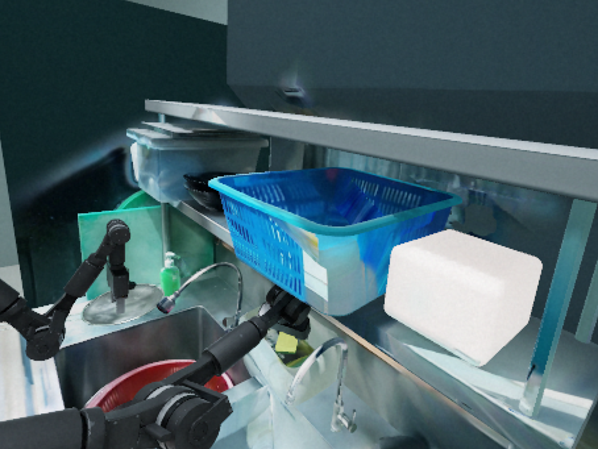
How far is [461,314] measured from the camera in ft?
1.552

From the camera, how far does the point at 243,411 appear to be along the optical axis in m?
1.038

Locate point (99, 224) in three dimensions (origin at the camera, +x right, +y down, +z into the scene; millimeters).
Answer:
(-706, -4, 1366)

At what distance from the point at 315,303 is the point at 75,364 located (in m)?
1.045

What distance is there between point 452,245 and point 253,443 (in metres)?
0.892

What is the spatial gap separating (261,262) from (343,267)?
210 millimetres

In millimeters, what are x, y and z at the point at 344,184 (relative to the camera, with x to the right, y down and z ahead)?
(134, -112, 978)

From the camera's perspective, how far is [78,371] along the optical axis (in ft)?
4.144

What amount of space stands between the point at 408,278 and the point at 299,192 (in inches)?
17.18

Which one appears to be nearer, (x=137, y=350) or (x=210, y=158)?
(x=210, y=158)

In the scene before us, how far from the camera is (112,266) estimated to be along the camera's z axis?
1.268 metres

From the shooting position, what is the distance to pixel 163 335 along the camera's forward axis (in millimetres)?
1406

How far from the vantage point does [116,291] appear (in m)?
1.244

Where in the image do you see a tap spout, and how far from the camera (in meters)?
(166, 304), 1.102 meters

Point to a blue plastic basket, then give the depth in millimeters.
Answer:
(304, 246), 543 millimeters

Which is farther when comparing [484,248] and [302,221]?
[484,248]

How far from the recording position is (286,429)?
104.6cm

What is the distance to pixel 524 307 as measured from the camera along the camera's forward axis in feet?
1.718

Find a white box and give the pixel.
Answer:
[443,271]

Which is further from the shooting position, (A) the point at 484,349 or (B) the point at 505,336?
(B) the point at 505,336
